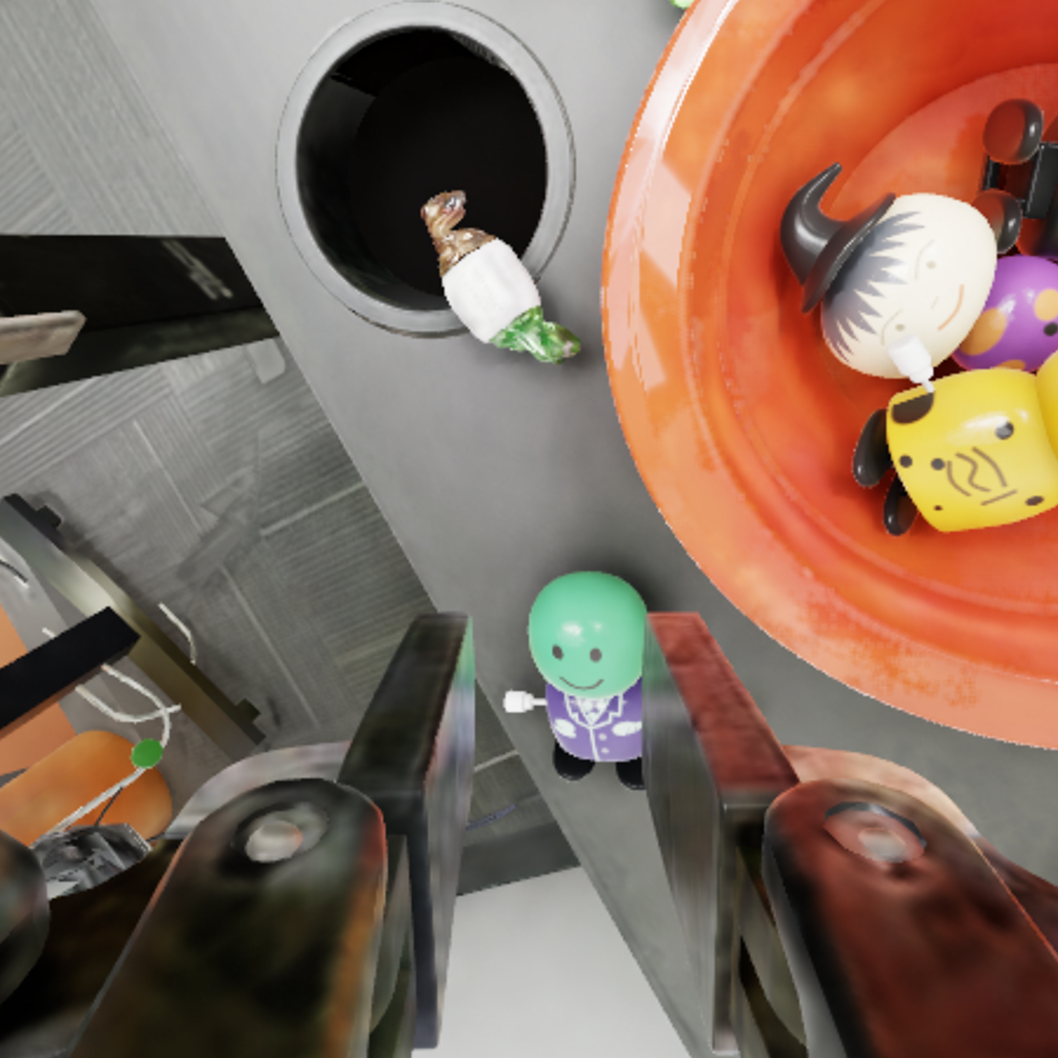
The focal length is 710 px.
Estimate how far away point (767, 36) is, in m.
0.120
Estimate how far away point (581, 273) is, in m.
0.189
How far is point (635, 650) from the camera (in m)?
0.186
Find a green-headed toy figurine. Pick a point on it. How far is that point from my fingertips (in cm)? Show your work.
Where the fingertips would meet: at (557, 695), depth ≈ 8.8 cm
Green-headed toy figurine: at (581, 621), depth ≈ 18.4 cm
Forward = object depth − fingertip depth = 18.4 − 8.8 = 9.6 cm
Right of the fingertips ≈ 1.0 cm
Down from the fingertips ≈ 1.6 cm
Straight-line distance = √(forward² + right² + down²) = √(9.6² + 1.0² + 1.6²) = 9.8 cm
